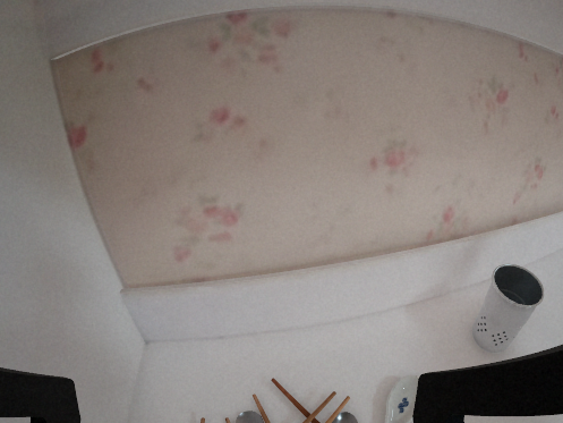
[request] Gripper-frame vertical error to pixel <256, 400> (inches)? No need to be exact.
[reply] In the gripper frame, the vertical correction needed to align with pixel <256, 400> is 5 inches down.
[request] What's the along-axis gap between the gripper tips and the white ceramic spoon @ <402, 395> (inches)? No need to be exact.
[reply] Moving straight along its axis, the tool tip reaches the level of the white ceramic spoon @ <402, 395> after 9 inches.
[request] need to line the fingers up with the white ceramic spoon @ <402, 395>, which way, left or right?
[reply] With respect to the fingers, the white ceramic spoon @ <402, 395> is located on the right.
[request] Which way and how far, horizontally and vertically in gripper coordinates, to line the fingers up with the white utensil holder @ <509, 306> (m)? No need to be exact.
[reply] To line the gripper up with the white utensil holder @ <509, 306> in its own frame, it should move 0.30 meters to the right and 0.03 meters down.
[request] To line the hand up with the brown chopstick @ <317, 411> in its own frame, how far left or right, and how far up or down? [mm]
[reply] In the gripper's frame, pointing the fingers straight at the brown chopstick @ <317, 411> calls for a shift of 69 millimeters to the right and 129 millimeters down.
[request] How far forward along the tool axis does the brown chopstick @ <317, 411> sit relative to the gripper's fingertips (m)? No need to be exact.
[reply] The approach-axis offset between the TCP and the brown chopstick @ <317, 411> is 0.22 meters.
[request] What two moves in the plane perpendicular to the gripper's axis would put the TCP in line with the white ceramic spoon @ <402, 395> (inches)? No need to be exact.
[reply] To center the white ceramic spoon @ <402, 395> on the tool axis, the gripper moves 7 inches to the right and 5 inches down.
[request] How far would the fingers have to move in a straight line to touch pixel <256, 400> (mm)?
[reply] The distance separating pixel <256, 400> from the fingertips is 297 millimeters.
